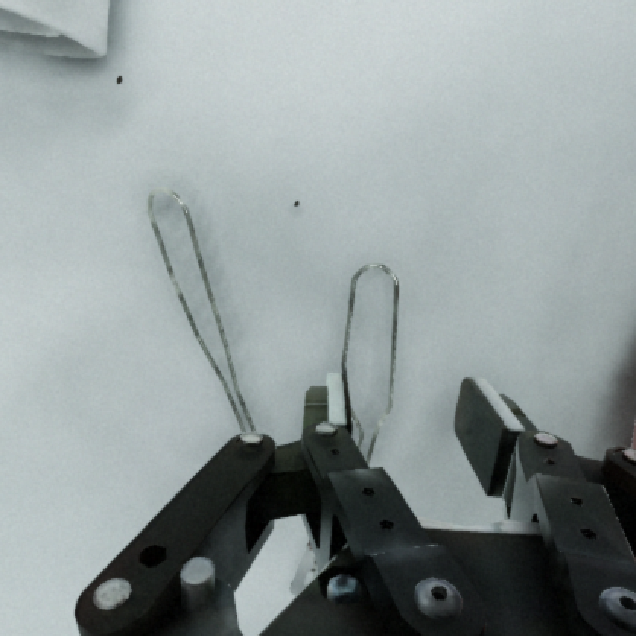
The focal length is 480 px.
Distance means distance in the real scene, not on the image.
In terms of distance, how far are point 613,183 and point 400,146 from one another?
7.2 cm

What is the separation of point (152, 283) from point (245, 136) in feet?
0.20

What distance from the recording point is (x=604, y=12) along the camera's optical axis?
0.504 ft

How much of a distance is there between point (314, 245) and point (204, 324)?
5.2 cm

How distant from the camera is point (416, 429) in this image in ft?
0.67

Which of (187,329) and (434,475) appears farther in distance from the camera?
(434,475)

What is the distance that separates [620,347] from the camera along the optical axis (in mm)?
191

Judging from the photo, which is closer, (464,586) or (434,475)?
(464,586)

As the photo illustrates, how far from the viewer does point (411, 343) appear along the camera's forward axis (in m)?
0.19

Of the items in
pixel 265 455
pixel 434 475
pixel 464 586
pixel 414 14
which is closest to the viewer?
pixel 464 586

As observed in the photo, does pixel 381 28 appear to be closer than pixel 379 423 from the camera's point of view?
Yes

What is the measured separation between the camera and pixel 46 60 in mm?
155

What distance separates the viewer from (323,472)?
0.335ft

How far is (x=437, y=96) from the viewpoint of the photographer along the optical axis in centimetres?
16.0

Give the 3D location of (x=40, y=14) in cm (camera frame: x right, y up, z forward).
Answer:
(-6.6, 7.1, 12.0)

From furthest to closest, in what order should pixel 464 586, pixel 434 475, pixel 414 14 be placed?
pixel 434 475, pixel 414 14, pixel 464 586

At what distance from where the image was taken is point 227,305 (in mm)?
183

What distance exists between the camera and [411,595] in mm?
64

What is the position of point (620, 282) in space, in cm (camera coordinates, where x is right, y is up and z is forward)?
(10.8, 1.1, 18.2)

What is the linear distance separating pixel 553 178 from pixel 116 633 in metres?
0.17

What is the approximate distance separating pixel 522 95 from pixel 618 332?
0.308 feet

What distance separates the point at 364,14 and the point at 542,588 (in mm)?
154

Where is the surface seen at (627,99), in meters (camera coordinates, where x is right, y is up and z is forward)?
(0.094, 0.065, 0.161)
